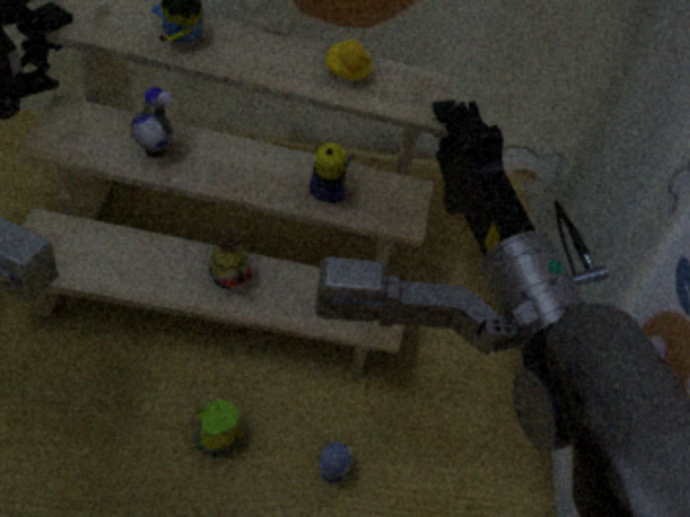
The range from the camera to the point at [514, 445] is 72.1cm.
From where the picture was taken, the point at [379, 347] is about 70.1cm away.
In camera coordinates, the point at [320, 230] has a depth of 83.5cm.
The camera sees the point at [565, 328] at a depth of 52.1cm.
